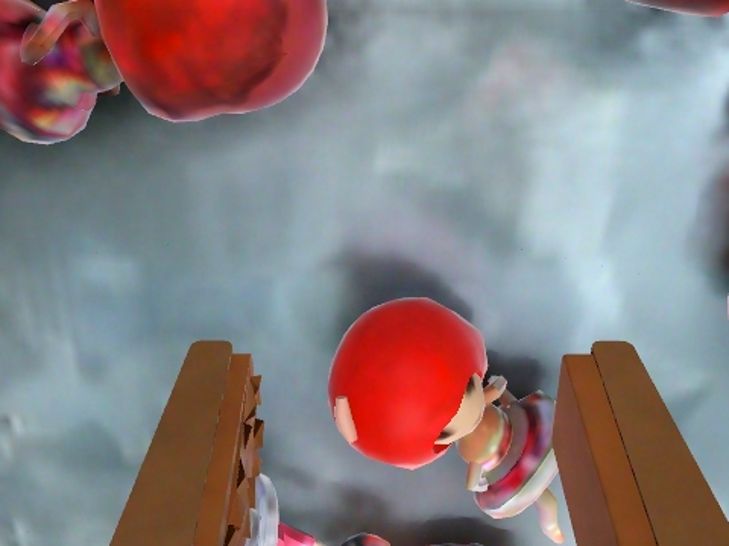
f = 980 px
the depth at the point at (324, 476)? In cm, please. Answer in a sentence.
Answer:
Relative to the camera, the point at (324, 476) sits at a depth of 14.8 cm.
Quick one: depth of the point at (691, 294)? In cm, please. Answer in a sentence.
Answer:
The distance from the camera to the point at (691, 294) is 12.5 cm.
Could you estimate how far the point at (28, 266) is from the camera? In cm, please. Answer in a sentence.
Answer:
Looking through the camera, the point at (28, 266) is about 12.3 cm away.
